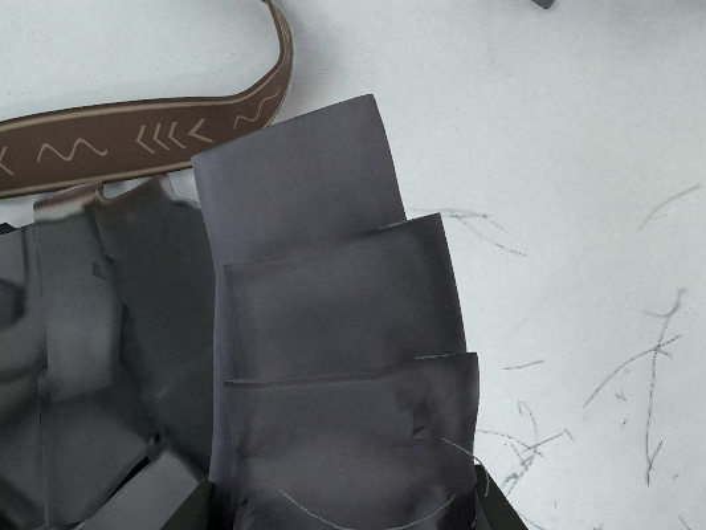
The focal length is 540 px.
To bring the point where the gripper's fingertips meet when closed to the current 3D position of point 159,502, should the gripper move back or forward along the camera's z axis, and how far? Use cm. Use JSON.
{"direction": "forward", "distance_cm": 11.3}

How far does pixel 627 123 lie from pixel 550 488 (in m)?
0.19

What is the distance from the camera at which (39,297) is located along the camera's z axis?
25.6 centimetres

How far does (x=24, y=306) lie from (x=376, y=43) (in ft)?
0.68

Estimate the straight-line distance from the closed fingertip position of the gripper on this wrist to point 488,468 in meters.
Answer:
0.18

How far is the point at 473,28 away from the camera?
0.26 m

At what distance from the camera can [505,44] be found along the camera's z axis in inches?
10.16

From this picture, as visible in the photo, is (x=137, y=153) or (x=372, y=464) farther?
(x=137, y=153)

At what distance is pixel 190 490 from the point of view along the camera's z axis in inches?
9.24

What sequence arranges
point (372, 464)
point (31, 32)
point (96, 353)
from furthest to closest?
point (31, 32)
point (96, 353)
point (372, 464)

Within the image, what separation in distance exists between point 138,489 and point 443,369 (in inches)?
7.31

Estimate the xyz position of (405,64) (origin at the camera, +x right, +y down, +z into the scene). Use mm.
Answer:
(26, -99, 264)

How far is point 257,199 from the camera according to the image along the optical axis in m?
0.11

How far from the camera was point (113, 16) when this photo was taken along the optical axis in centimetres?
28.0

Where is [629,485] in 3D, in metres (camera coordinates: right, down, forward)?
(0.141, 0.112, 0.268)

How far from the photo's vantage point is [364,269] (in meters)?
0.10

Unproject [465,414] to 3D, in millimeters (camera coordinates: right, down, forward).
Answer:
(21, 28, 100)

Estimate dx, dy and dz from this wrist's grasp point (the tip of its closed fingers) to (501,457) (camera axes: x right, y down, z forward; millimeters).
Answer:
(79, 52, 159)

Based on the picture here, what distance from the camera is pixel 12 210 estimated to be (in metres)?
0.30

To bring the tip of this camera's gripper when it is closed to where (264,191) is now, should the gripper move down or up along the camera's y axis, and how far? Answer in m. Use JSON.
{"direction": "up", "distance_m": 0.063}

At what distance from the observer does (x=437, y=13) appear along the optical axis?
261 mm

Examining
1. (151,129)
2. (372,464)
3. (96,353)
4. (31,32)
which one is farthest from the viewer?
(31,32)

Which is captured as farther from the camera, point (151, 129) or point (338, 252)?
point (151, 129)

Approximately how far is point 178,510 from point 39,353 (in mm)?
181

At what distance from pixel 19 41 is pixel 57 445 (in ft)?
0.68

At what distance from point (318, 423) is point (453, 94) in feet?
0.67

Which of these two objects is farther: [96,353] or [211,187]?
[96,353]
